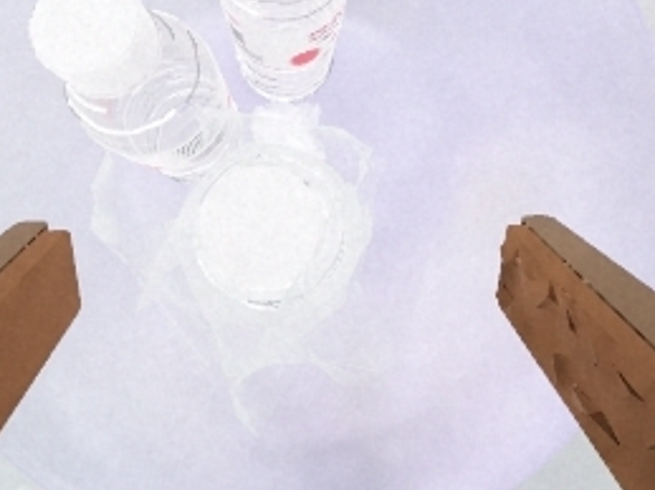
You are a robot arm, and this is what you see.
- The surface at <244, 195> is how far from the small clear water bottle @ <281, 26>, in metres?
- around 0.092 metres
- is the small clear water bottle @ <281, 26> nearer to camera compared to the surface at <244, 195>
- no
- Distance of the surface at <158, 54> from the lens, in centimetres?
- around 13.7 centimetres
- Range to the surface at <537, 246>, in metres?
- around 0.060 metres
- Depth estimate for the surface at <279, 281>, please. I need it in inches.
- around 5.0 inches
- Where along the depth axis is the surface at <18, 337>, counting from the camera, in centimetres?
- around 5.1 centimetres
